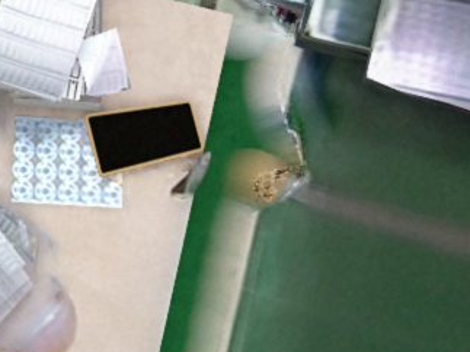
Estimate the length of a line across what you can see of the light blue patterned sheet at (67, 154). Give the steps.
Physical size ~ 12.3 cm
Edges: (65, 204), (70, 119)
Size in pixels = sqrt((70 - 65)**2 + (204 - 119)**2) = 85 px
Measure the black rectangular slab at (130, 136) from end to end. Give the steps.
Physical size ~ 15.7 cm
Edges: (91, 146), (197, 120)
Size in pixels = sqrt((197 - 91)**2 + (146 - 120)**2) = 109 px
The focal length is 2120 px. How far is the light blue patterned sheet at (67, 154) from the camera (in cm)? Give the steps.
Distance from the camera = focal length * physical size / size in pixels = 2120 * 12.3 / 85 = 306.8 cm
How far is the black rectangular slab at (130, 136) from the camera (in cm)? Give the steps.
Distance from the camera = focal length * physical size / size in pixels = 2120 * 15.7 / 109 = 305.4 cm
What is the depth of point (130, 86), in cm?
292.9
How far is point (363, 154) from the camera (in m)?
3.130
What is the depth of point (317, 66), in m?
3.135
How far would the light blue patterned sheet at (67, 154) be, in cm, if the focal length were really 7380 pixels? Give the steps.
Distance from the camera = focal length * physical size / size in pixels = 7380 * 12.3 / 85 = 1067.9 cm
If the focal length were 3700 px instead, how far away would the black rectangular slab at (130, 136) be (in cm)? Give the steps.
Distance from the camera = focal length * physical size / size in pixels = 3700 * 15.7 / 109 = 532.9 cm
